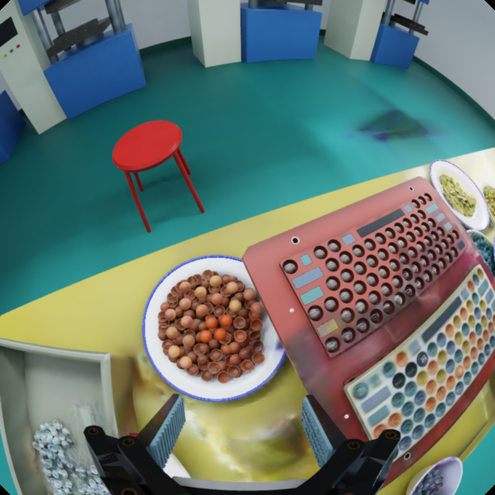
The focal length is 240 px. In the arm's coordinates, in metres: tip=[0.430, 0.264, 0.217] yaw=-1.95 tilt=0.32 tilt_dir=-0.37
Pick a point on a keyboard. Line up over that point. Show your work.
Keyboard: pixel (446, 369)
Spot straight below the gripper: (245, 384)
Gap right in the picture: about 0.232 m
Gap up in the picture: about -0.011 m, after correcting for the viewing angle (in raw pixels, the point is above the landing spot)
Picture right, in the arm's axes = (cos(yaw), sin(yaw)) = (cos(-1.95), sin(-1.95)) = (-0.370, -0.929)
Picture up, in the arm's axes = (-sin(yaw), cos(yaw)) = (0.929, -0.370)
Move = gap right * picture right + gap up * picture up = 0.232 * (-0.370, -0.929) + (-0.011) * (0.929, -0.370) = (-0.096, -0.211) m
Target = tip + move = (0.430, 0.264) + (-0.096, -0.211) = (0.334, 0.053) m
Length of the move = sqrt((-0.096)^2 + (-0.211)^2) = 0.232 m
Lined up before the move (within 0.02 m)? 0.232 >= 0.02, so no
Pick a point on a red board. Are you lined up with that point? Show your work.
Red board: pixel (395, 246)
Spot straight below the gripper: (245, 384)
Gap right in the picture: about 0.195 m
Gap up in the picture: about 0.154 m
Picture right, in the arm's axes = (cos(yaw), sin(yaw)) = (cos(-1.95), sin(-1.95)) = (-0.370, -0.929)
Picture up, in the arm's axes = (-sin(yaw), cos(yaw)) = (0.929, -0.370)
Move = gap right * picture right + gap up * picture up = 0.195 * (-0.370, -0.929) + 0.154 * (0.929, -0.370) = (0.071, -0.238) m
Target = tip + move = (0.430, 0.264) + (0.071, -0.238) = (0.501, 0.026) m
Length of the move = sqrt(0.071^2 + (-0.238)^2) = 0.248 m
Lined up (within 0.02 m)? 0.248 >= 0.02, so no
